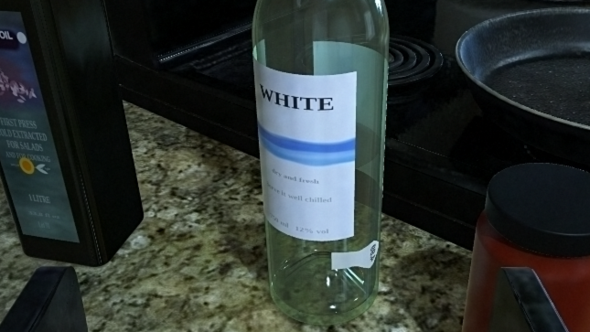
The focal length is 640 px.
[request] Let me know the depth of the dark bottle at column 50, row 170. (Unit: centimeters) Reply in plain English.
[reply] Estimated at 43 cm.
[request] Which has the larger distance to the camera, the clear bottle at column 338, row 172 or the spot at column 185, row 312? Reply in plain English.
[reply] The spot at column 185, row 312 is further away.
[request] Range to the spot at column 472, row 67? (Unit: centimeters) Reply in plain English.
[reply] It's 57 cm away.
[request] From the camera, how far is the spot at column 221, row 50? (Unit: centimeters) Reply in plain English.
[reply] About 71 cm.
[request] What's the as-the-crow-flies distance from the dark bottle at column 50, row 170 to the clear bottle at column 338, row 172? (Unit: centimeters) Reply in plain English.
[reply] Estimated: 20 cm.
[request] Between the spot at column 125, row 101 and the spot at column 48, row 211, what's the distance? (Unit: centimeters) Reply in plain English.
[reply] Somewhere around 30 cm.
